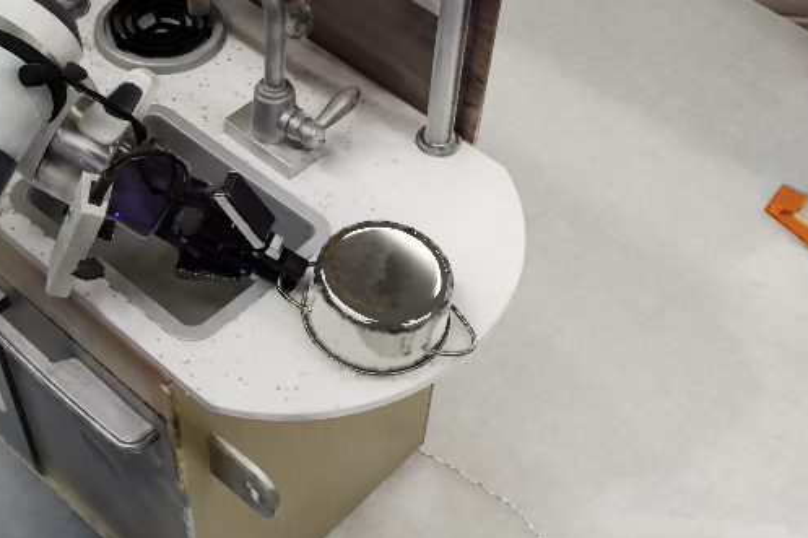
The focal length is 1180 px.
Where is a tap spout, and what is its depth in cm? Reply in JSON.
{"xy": [273, 36], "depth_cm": 103.3}
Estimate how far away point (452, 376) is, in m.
1.680
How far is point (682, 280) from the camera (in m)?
1.830
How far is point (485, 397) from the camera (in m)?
1.662
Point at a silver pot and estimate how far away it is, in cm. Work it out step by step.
Location: (369, 303)
Edges: (304, 327), (453, 273)
Size in the image = sqrt((453 - 304)^2 + (327 - 273)^2) = 158 px
Physical size: about 13.4 cm
Distance = focal length * physical size / size in the image = 1180 * 13.4 / 158 = 100.1 cm
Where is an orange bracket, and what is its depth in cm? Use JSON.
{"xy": [782, 213], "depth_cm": 192.4}
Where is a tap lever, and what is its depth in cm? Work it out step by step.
Location: (304, 130)
Edges: (295, 141), (345, 87)
Size in the image = sqrt((345 - 295)^2 + (141 - 87)^2) = 74 px
Physical size: about 7.1 cm
Distance = focal length * physical size / size in the image = 1180 * 7.1 / 74 = 113.2 cm
